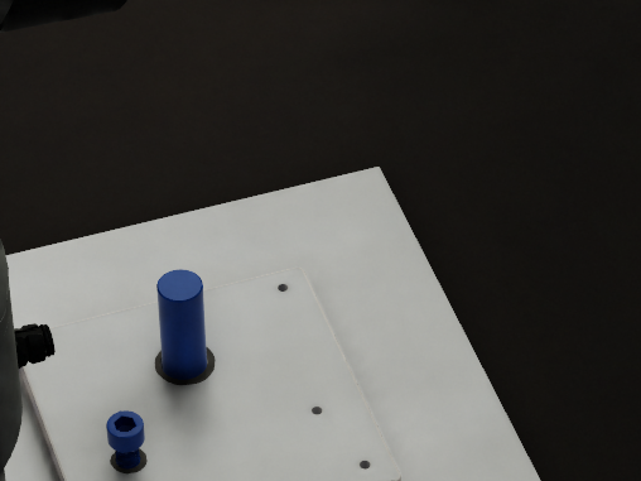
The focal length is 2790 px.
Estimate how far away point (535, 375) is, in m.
1.021
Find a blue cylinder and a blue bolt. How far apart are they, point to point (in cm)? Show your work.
Blue cylinder: at (183, 346), depth ≈ 98.4 cm
Blue bolt: at (131, 437), depth ≈ 95.4 cm
Difference across the image ≈ 3.5 cm
Depth difference = 98.4 - 95.4 = 3.0 cm
Total distance = √(difference across the image² + depth difference²) = √(3.5² + 3.0²) = 4.6 cm
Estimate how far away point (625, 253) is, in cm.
106.3
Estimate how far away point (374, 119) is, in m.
1.111
